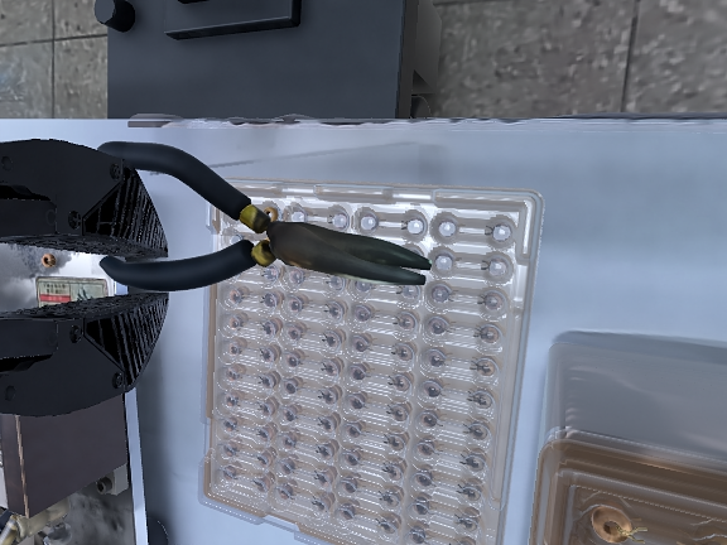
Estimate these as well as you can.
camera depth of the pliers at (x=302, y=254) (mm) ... 166
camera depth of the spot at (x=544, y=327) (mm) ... 274
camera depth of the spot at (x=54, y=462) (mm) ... 279
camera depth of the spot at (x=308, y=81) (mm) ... 773
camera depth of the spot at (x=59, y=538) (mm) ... 307
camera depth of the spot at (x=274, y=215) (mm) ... 301
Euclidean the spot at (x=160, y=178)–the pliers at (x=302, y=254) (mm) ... 236
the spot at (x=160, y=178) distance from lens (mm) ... 354
